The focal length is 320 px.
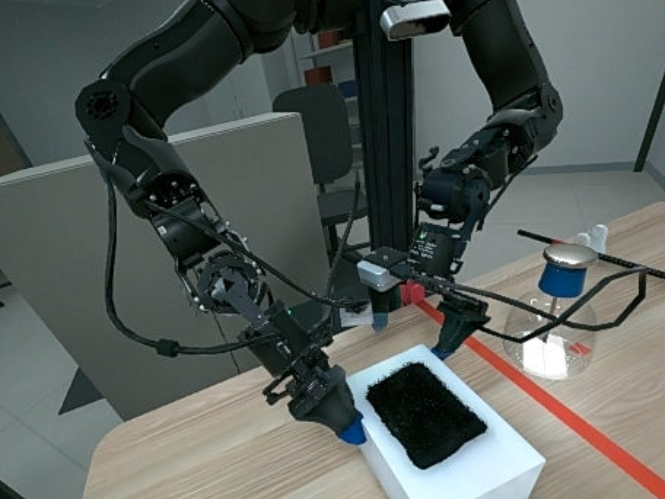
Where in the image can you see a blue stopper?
(572, 267)

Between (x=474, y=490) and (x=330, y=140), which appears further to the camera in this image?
(x=330, y=140)

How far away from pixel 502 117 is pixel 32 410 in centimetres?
217.1

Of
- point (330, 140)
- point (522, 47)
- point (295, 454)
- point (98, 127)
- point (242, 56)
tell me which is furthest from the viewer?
point (330, 140)

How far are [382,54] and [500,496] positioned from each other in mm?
512

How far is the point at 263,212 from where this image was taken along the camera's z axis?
1024 millimetres

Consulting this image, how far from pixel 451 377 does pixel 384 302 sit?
15.1 centimetres

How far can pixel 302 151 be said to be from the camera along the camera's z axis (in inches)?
39.77

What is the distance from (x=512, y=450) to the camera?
25.3cm

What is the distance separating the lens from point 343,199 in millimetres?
2058

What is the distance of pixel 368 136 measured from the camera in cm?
52.5

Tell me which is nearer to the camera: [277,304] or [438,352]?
[277,304]

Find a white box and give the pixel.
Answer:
(484, 477)

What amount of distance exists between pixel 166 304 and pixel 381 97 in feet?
2.923

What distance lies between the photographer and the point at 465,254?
2101 mm

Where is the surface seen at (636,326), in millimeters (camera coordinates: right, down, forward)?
(415, 110, 454)

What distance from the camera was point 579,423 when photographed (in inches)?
13.40

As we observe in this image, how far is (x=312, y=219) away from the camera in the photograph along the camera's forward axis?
110.1cm

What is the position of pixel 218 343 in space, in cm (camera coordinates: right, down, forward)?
(-42.5, 35.2, 111.9)
